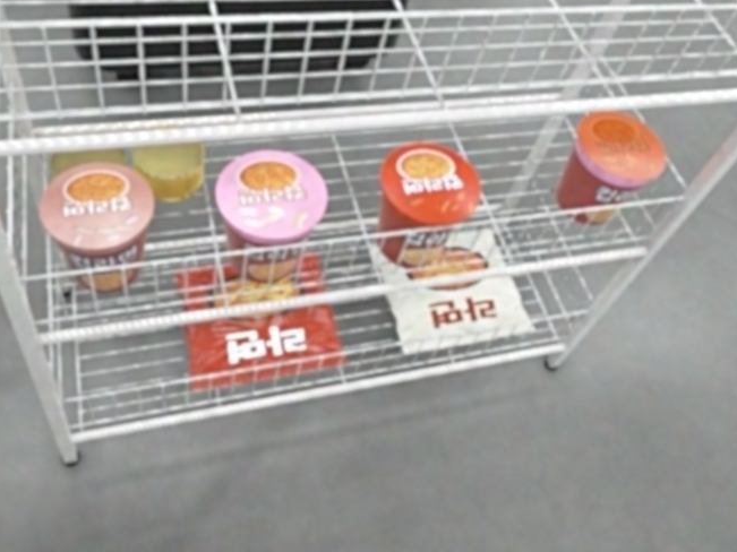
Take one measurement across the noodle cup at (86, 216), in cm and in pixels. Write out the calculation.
Physical size ≈ 9.3 cm
Edge pixels: (43, 222), (153, 208)
Size in pixels = √((153 - 43)² + (222 - 208)²) = 111 px
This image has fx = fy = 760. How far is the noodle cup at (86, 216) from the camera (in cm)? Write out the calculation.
Distance from the camera = focal length · physical size / size in pixels = 760 · 9.3 / 111 = 63.7 cm
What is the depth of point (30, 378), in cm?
99.3
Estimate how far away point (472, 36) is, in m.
1.62
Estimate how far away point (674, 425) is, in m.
1.12
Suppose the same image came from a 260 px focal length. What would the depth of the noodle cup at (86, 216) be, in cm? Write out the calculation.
Distance from the camera = focal length · physical size / size in pixels = 260 · 9.3 / 111 = 21.8 cm
